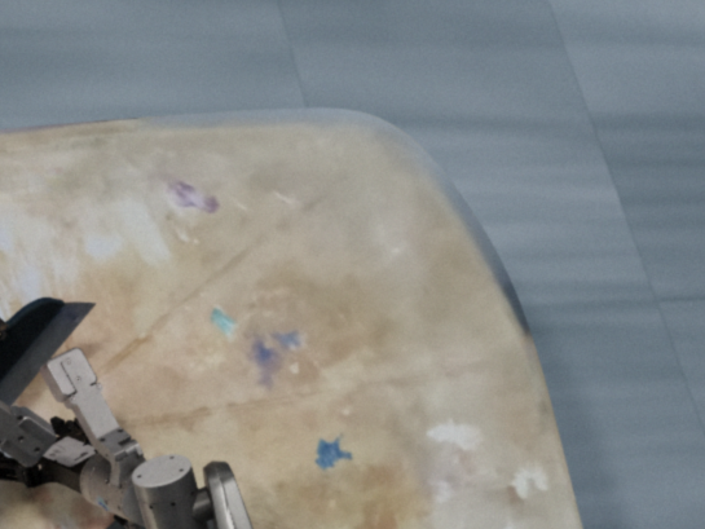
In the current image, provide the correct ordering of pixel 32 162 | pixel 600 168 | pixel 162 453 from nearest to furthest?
pixel 162 453 < pixel 32 162 < pixel 600 168

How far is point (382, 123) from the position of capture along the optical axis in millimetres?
2336

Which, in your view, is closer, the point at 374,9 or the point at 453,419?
the point at 453,419

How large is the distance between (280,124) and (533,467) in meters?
0.55

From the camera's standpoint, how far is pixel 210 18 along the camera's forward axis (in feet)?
10.85

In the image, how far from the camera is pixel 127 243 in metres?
2.10

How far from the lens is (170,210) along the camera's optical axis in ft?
7.03

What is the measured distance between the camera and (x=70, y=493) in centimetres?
189.9

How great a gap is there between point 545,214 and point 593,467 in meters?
0.53

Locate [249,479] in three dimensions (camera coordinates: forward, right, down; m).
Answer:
(1.981, -0.116, 0.241)

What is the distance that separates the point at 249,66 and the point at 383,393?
1.30 m

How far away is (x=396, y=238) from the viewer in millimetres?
2238

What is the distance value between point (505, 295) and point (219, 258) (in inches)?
14.82

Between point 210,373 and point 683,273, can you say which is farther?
point 683,273

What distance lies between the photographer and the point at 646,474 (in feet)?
10.11

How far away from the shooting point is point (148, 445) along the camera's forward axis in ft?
6.43

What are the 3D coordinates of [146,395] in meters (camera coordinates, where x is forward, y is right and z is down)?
(1.995, -0.233, 0.148)

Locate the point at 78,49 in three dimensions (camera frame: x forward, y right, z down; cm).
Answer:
(316.3, -49.0, -38.3)

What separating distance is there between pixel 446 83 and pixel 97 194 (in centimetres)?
141.6

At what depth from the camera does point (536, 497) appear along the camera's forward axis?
6.885ft

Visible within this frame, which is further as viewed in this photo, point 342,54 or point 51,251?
point 342,54

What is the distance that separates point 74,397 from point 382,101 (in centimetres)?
171.3

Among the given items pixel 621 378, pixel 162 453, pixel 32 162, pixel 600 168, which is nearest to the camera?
pixel 162 453
